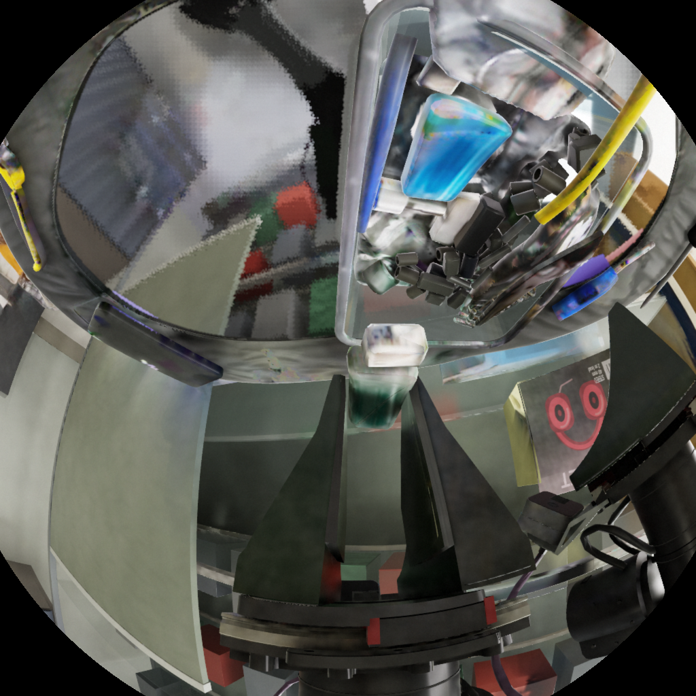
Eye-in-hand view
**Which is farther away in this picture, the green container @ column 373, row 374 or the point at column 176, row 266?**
The point at column 176, row 266

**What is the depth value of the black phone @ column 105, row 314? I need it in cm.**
17.4cm

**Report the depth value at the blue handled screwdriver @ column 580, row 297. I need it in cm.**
17.2cm

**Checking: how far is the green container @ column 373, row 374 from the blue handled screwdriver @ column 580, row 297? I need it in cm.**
21.2cm

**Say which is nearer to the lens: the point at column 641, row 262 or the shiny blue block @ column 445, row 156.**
The shiny blue block @ column 445, row 156

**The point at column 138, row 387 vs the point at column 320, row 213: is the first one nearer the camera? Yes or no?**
No

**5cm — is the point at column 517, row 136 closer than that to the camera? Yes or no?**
No

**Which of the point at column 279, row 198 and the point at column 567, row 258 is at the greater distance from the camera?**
The point at column 279, row 198

